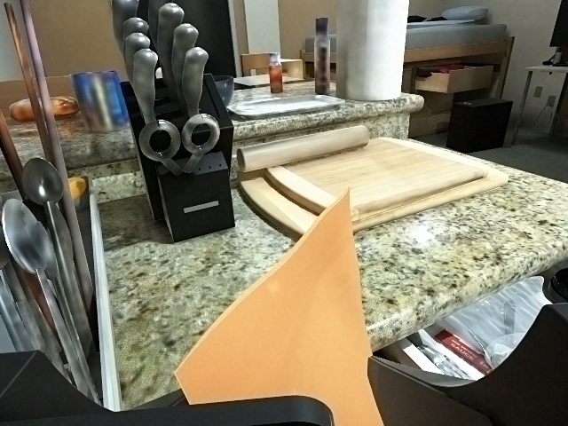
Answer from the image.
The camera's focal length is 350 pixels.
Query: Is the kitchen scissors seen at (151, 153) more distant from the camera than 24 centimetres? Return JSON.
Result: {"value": true}
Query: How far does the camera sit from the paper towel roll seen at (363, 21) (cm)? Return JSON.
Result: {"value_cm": 76.3}
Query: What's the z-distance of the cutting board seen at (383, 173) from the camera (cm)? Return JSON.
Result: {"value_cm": 62.4}
